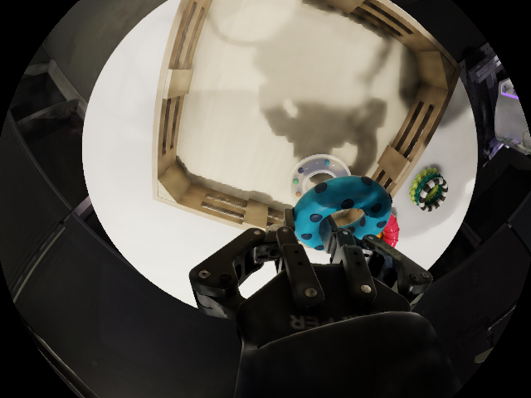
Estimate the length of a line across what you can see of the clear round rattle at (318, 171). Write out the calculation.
Actual span ≈ 7.3 cm
Edge pixels: (287, 188), (340, 160)
Apparent span = √((340 - 287)² + (188 - 160)²) = 60 px
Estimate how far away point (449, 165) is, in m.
0.201
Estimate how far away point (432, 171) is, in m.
0.200
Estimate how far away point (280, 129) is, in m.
0.207
